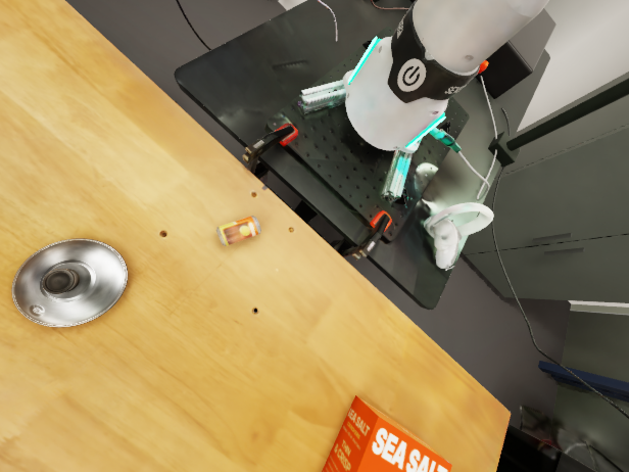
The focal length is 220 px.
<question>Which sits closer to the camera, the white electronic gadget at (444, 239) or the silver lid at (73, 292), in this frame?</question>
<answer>The silver lid.</answer>
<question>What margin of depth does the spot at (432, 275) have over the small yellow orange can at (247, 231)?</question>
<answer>Roughly 13.0 cm.</answer>
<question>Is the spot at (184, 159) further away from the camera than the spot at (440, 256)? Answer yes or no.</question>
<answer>No.</answer>
